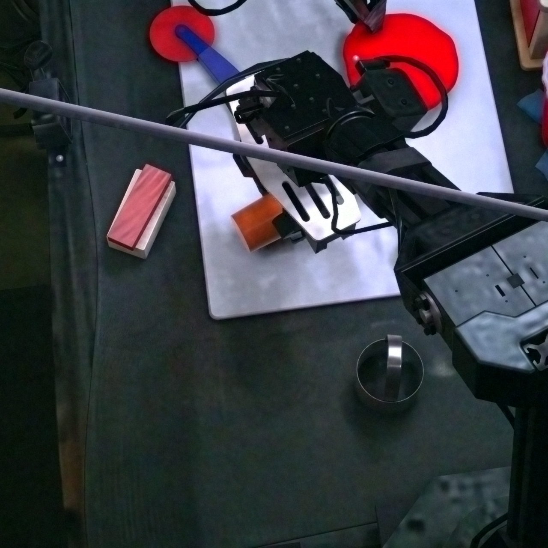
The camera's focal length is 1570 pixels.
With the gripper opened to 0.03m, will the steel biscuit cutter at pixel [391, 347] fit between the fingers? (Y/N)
N
